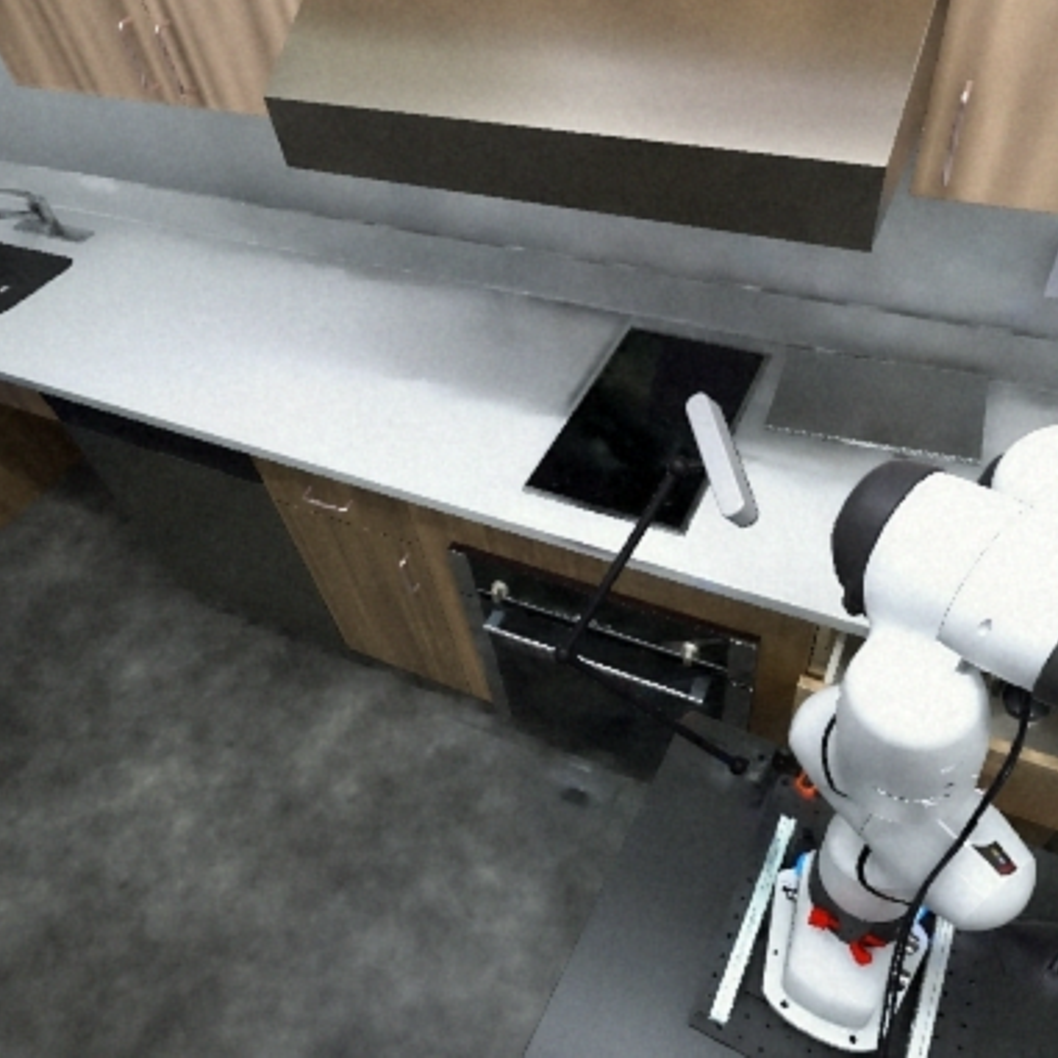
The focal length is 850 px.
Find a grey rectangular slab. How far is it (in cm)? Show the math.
Location: (939, 401)
Edges: (778, 387), (985, 421)
Size in the image = sqrt((985 - 778)^2 + (421 - 387)^2) = 210 px
Real size ≈ 35.6 cm
Distance from the camera = focal length * real size / size in the image = 850 * 35.6 / 210 = 144.1 cm
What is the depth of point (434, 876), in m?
1.921
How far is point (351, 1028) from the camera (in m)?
1.731
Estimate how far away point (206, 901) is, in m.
1.930
